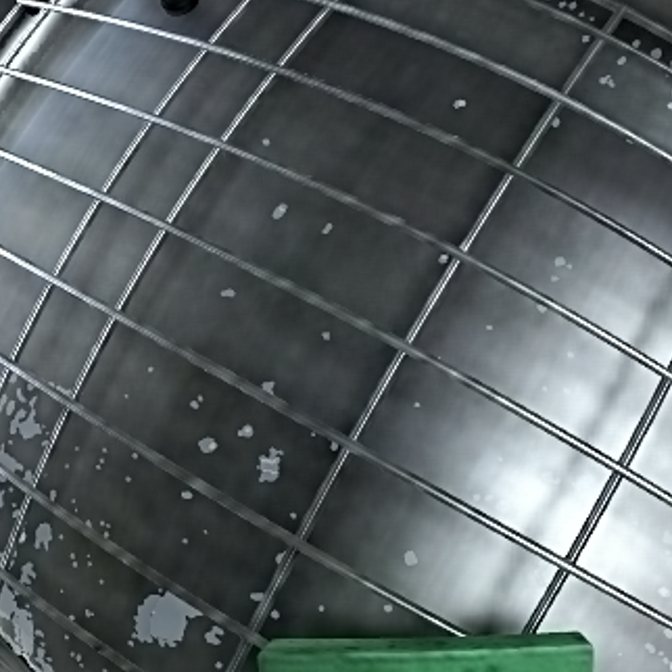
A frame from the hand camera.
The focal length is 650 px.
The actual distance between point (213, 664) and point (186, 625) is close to 0.015 m.
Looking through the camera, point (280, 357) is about 0.191 m away.
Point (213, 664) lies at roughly 0.178 m from the camera.
